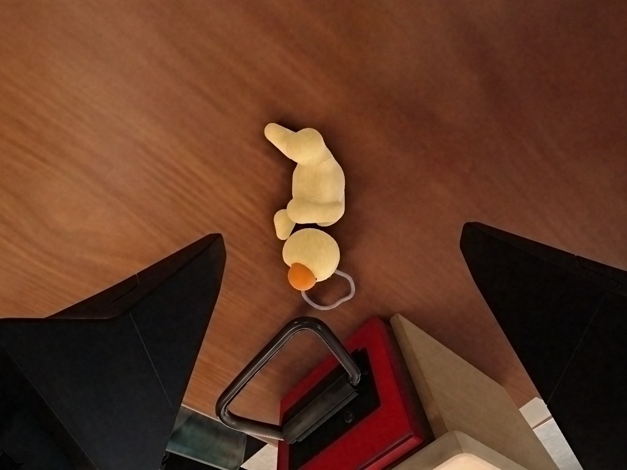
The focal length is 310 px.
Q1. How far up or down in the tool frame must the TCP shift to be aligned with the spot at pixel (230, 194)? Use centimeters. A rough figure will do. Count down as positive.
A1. 1

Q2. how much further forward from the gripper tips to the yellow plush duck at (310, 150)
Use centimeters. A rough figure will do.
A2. 5

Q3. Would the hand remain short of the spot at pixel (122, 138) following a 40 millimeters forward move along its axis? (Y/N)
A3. Y.

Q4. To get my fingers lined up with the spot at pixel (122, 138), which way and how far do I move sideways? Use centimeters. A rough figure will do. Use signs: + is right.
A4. -11

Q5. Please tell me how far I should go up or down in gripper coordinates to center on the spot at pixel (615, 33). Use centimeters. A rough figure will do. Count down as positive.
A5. -7

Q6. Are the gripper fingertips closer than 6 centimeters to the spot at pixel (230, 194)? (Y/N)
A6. N.

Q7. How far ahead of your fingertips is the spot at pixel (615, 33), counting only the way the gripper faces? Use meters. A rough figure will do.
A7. 0.08

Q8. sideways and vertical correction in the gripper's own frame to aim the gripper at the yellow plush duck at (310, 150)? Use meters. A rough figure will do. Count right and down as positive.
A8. [-0.01, -0.02]

